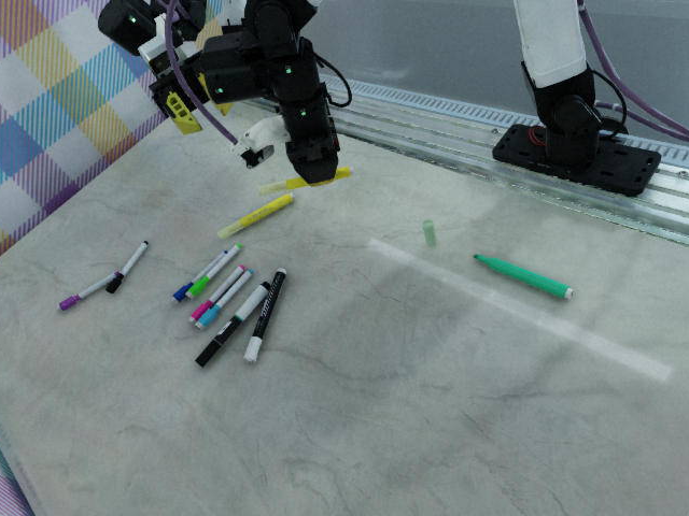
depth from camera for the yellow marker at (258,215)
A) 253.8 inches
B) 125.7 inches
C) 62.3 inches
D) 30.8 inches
D
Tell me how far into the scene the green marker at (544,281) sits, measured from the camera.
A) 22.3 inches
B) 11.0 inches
A
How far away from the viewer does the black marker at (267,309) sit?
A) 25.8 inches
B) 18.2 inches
A
